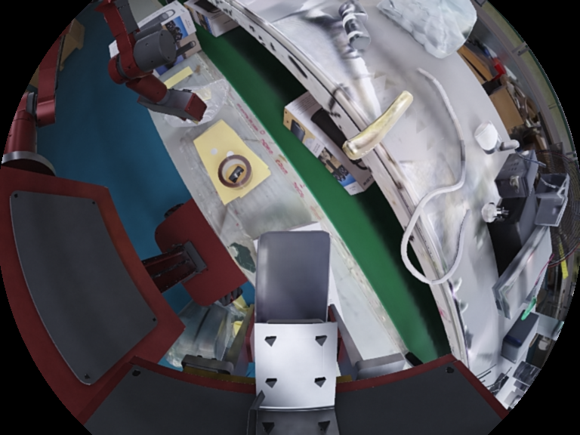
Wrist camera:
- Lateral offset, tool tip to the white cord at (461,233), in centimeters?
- My estimate is 25.2cm to the right.
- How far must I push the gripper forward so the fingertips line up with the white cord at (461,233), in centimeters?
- It's 8.0cm.
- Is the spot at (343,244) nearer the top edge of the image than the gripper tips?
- Yes.
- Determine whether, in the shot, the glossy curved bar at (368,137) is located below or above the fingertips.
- The glossy curved bar at (368,137) appears above the fingertips in the shot.
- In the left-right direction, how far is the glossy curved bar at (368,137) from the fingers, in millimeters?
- 82mm to the right.
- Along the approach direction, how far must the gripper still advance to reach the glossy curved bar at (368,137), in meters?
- Around 0.064m forward.
